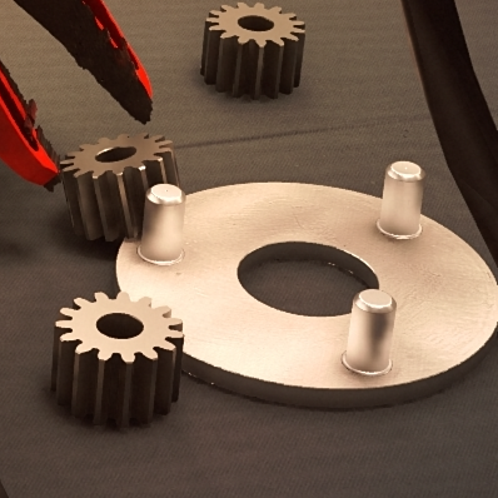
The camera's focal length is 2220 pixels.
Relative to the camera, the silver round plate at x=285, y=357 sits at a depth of 75 cm.
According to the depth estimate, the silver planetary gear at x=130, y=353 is 71 cm from the camera.
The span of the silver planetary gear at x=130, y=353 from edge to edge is 4 cm.
